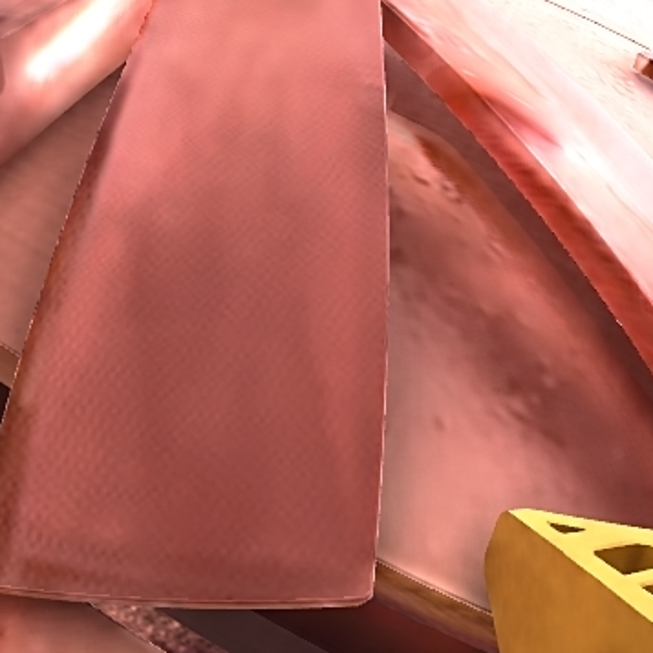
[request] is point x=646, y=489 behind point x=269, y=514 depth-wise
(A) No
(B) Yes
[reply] B
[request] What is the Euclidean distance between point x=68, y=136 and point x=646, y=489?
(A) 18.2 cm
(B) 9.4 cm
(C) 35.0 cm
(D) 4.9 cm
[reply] A
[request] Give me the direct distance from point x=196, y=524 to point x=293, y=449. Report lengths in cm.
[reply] 1.9 cm
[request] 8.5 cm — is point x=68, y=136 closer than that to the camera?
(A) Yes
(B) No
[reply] B
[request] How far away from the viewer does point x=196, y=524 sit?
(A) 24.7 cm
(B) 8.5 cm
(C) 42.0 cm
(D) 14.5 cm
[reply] B
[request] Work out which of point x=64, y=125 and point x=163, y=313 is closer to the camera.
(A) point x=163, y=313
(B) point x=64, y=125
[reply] A
